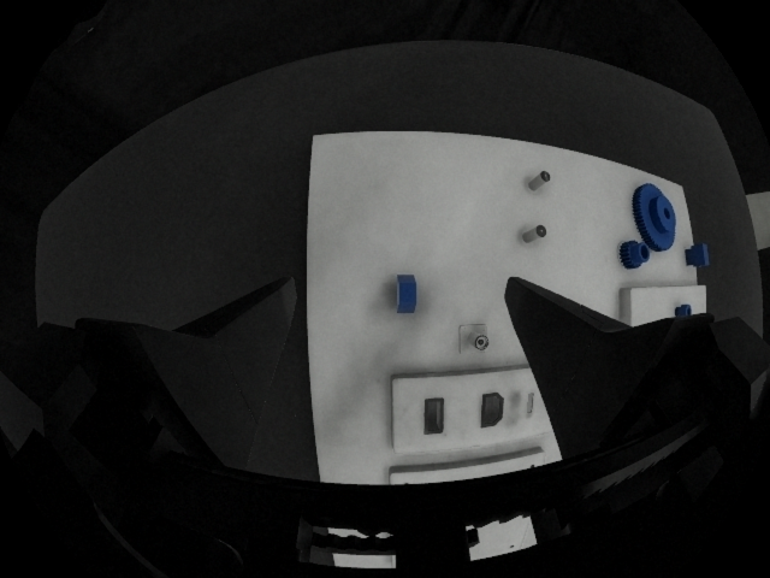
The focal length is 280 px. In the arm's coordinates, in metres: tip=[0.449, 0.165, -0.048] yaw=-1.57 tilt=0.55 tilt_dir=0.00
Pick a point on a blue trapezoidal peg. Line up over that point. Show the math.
Blue trapezoidal peg: pixel (403, 290)
Where the gripper would land: (398, 292)
Gap right in the image ≈ 0.003 m
Gap up in the image ≈ 0.001 m
Image right, in the arm's axes = (cos(yaw), sin(yaw)) = (cos(-1.57), sin(-1.57)) = (0.001, -1.000)
Image up, in the arm's axes = (-sin(yaw), cos(yaw)) = (1.000, 0.001)
Move = gap right × image right + gap up × image up = 0.003 × (0.001, -1.000) + 0.001 × (1.000, 0.001) = (0.001, -0.003) m
Target = tip + move = (0.449, 0.165) + (0.001, -0.003) = (0.450, 0.162) m
Length of the move = √(0.001² + (-0.003)²) = 0.003 m
Already lined up (within 0.02 m)? 0.003 < 0.02, so yes
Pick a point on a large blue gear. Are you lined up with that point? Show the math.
Large blue gear: pixel (662, 213)
Where the gripper would land: (398, 292)
Gap right in the image ≈ 0.229 m
Gap up in the image ≈ 0.066 m
Image right, in the arm's axes = (cos(yaw), sin(yaw)) = (cos(-1.57), sin(-1.57)) = (0.001, -1.000)
Image up, in the arm's axes = (-sin(yaw), cos(yaw)) = (1.000, 0.001)
Move = gap right × image right + gap up × image up = 0.229 × (0.001, -1.000) + 0.066 × (1.000, 0.001) = (0.066, -0.229) m
Target = tip + move = (0.449, 0.165) + (0.066, -0.229) = (0.515, -0.064) m
Length of the move = √(0.066² + (-0.229)²) = 0.238 m
Lined up (within 0.02 m)? 0.238 ≥ 0.02, so no
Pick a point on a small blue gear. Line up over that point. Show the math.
Small blue gear: pixel (632, 252)
Where the gripper would land: (398, 292)
Gap right in the image ≈ 0.183 m
Gap up in the image ≈ 0.030 m
Image right, in the arm's axes = (cos(yaw), sin(yaw)) = (cos(-1.57), sin(-1.57)) = (0.001, -1.000)
Image up, in the arm's axes = (-sin(yaw), cos(yaw)) = (1.000, 0.001)
Move = gap right × image right + gap up × image up = 0.183 × (0.001, -1.000) + 0.030 × (1.000, 0.001) = (0.030, -0.183) m
Target = tip + move = (0.449, 0.165) + (0.030, -0.183) = (0.479, -0.018) m
Length of the move = √(0.030² + (-0.183)²) = 0.185 m
Already lined up (within 0.02 m)? 0.185 ≥ 0.02, so no
